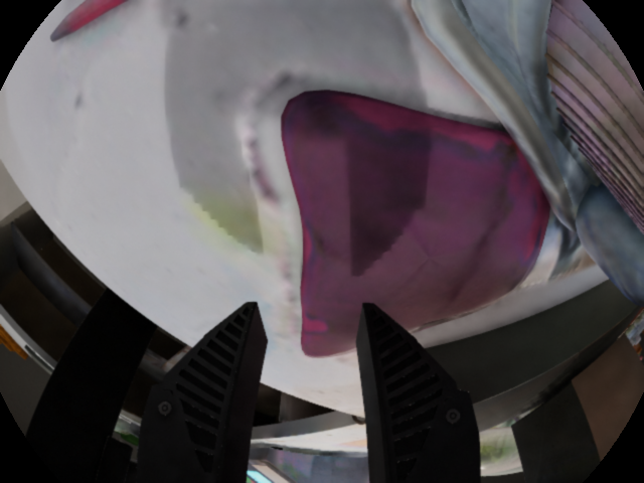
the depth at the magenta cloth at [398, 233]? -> 10.0 cm
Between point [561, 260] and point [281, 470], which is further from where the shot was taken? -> point [281, 470]
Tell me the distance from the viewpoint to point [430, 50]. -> 6.5 cm
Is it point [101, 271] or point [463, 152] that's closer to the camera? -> point [463, 152]
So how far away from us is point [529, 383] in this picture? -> 11.8 cm
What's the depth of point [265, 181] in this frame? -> 9.6 cm
